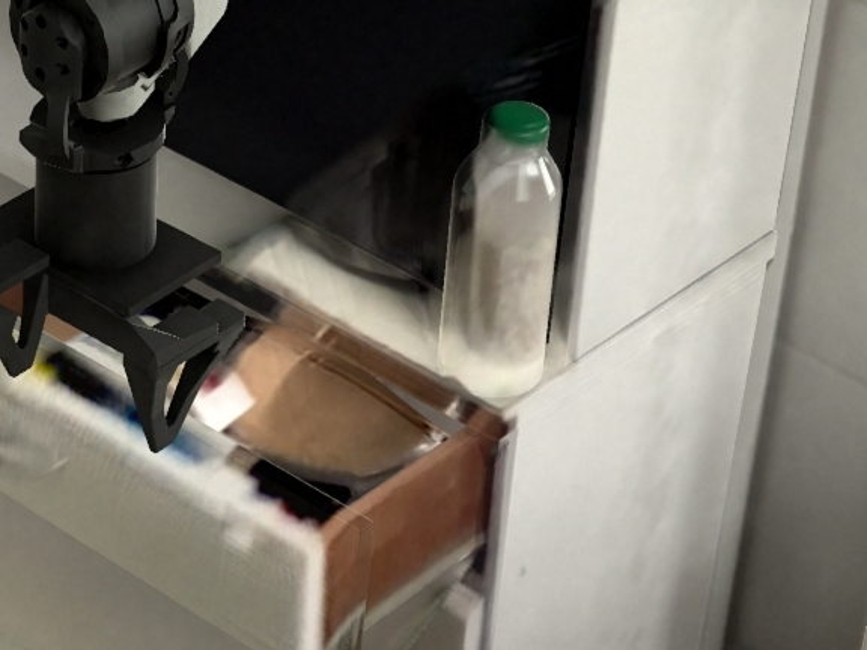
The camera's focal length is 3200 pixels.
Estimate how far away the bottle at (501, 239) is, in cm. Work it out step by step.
True size ≈ 21.8 cm
Opposite edges: (484, 397), (517, 100)
Size in pixels = √((517 − 484)² + (397 − 100)²) = 299 px
Depth = focal length × true size / size in pixels = 3200 × 21.8 / 299 = 233.3 cm
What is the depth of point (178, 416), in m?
1.538
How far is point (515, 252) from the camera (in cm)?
219.7
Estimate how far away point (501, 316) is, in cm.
222.4
